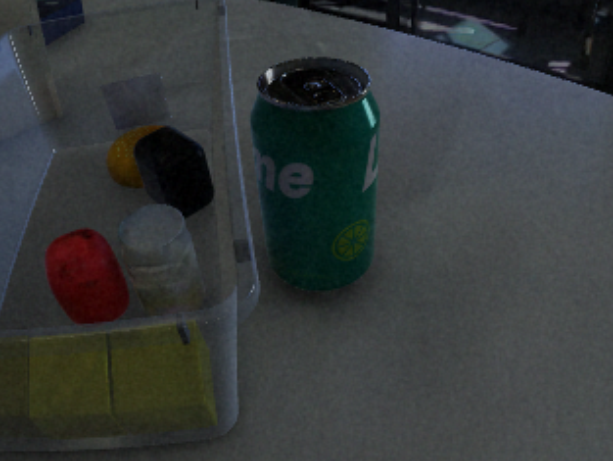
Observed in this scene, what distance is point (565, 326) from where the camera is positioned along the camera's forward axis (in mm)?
257

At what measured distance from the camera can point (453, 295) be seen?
284 mm

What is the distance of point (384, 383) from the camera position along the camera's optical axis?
0.245 meters

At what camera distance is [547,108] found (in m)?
0.443

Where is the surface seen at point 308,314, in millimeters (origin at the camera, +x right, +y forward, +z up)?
(1, 281, -47)

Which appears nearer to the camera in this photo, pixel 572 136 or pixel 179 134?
pixel 179 134

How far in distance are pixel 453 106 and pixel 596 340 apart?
27.4cm

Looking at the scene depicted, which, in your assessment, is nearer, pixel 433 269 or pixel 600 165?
pixel 433 269

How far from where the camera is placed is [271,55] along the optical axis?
1.820 ft

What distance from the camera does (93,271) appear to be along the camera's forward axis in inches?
9.69

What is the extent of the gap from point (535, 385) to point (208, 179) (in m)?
0.237

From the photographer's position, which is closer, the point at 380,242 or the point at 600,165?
the point at 380,242

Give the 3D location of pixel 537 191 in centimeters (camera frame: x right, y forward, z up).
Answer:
(17.3, 34.9, 2.6)

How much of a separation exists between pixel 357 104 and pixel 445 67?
1.141 feet

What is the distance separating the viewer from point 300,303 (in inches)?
11.34

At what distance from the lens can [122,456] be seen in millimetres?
219

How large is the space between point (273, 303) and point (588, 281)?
0.194m
